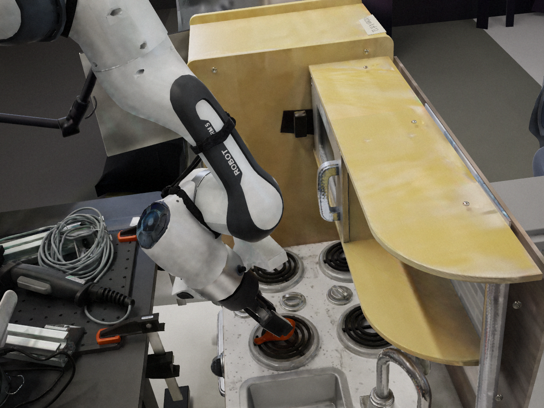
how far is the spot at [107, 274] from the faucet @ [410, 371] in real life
~57 cm
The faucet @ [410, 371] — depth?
~80 cm
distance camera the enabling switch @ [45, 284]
~103 cm
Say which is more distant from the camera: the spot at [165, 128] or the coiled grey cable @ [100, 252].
the spot at [165, 128]
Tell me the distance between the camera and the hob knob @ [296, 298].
~118 cm
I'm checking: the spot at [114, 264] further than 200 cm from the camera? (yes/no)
no
